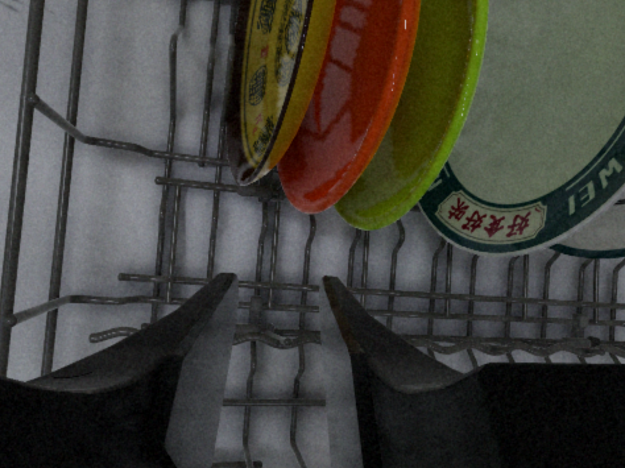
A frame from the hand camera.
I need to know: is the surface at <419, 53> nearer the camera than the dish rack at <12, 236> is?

no

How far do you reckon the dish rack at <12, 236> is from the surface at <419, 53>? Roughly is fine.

My estimate is 19 centimetres.

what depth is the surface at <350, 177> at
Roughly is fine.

19 centimetres.

